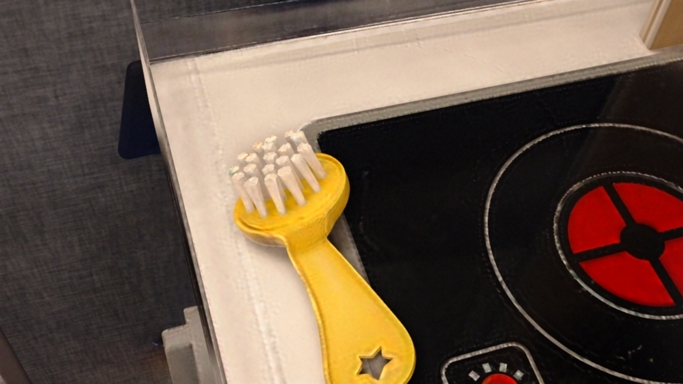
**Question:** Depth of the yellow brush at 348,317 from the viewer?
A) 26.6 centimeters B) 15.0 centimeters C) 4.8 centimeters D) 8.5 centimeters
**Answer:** A) 26.6 centimeters

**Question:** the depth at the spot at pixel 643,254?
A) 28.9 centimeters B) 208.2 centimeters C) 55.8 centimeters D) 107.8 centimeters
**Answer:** A) 28.9 centimeters

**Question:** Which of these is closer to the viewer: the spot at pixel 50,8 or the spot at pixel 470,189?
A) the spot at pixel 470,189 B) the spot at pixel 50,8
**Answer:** A) the spot at pixel 470,189

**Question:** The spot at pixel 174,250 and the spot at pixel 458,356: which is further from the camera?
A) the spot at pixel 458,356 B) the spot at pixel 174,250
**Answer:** B) the spot at pixel 174,250

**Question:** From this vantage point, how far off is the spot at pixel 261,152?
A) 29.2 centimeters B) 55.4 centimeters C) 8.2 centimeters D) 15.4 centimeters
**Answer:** A) 29.2 centimeters

